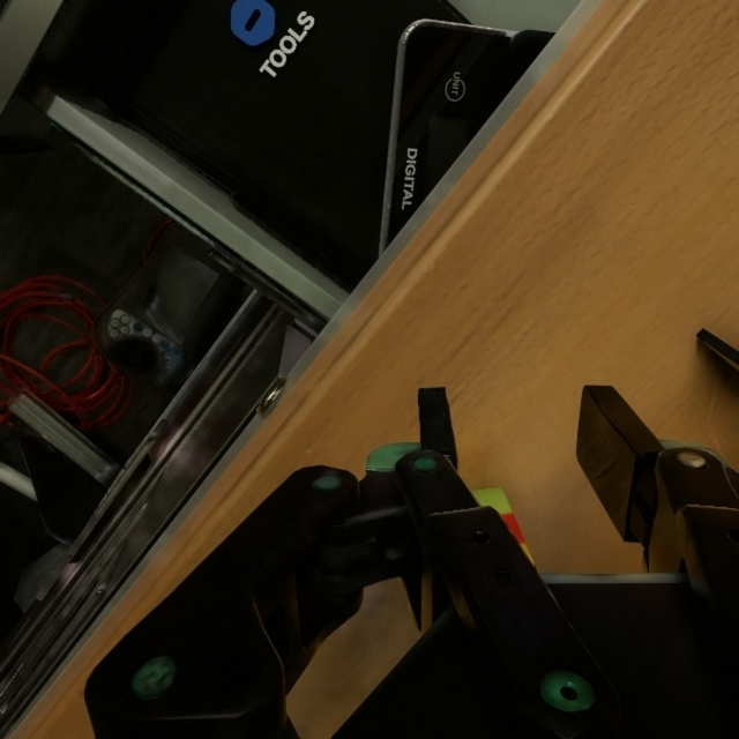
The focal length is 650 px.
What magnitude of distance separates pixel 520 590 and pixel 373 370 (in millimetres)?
172

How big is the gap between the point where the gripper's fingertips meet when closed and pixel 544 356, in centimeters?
9.2

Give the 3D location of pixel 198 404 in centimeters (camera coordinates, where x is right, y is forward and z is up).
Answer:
(-14.5, 55.4, -3.0)

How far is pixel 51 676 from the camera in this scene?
400mm

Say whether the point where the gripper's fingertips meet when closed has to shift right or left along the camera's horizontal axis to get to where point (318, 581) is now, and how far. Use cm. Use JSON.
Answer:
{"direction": "left", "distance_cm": 4.6}

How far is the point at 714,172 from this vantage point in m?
0.231

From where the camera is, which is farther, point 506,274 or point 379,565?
point 506,274

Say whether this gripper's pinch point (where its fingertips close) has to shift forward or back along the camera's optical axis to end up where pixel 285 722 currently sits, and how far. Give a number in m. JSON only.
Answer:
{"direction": "back", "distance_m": 0.087}

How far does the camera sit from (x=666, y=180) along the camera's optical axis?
231 millimetres

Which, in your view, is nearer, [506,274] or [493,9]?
[506,274]

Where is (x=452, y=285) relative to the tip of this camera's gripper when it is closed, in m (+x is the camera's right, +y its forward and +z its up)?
(-0.006, 0.073, 0.044)

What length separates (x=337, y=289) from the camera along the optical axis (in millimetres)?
363

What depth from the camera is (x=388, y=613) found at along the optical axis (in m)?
0.297

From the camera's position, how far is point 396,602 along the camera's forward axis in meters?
0.295

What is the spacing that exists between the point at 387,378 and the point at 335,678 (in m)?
0.156

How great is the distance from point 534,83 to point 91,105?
0.708 feet

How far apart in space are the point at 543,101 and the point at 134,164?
7.50 inches

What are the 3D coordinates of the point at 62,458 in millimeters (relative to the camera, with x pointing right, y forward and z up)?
(-607, 1292, -177)

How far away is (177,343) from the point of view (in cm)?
114.9

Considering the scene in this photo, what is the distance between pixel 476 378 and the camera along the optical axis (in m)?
0.256

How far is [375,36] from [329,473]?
0.273 meters

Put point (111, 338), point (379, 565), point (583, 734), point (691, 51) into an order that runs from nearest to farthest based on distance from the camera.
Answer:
point (583, 734) → point (379, 565) → point (691, 51) → point (111, 338)

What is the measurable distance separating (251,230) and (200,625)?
0.908ft

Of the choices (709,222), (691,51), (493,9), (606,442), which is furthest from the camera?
(493,9)

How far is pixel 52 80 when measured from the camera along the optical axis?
31.5cm

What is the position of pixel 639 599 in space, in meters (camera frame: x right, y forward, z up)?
(0.037, 0.091, -0.032)

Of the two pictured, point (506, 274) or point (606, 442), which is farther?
point (506, 274)
